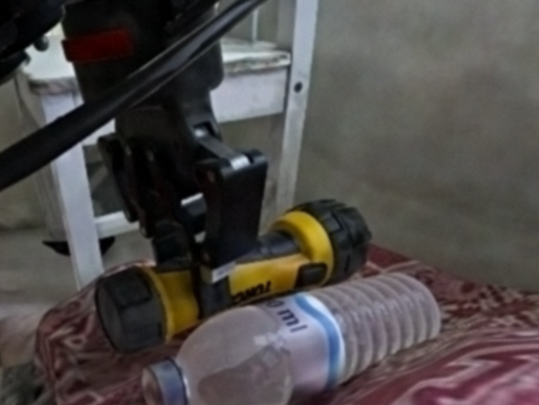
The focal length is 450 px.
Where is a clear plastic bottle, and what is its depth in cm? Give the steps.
Pixel: (275, 341)
Edges: (293, 294), (325, 390)
Apparent size = sqrt((325 - 293)^2 + (390 - 294)^2) = 101 px
Actual size: about 5.7 cm
Distance = focal length * actual size / apparent size = 450 * 5.7 / 101 = 25.4 cm
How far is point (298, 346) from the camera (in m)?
0.23
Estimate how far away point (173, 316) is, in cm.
25.9
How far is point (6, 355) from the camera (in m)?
0.39
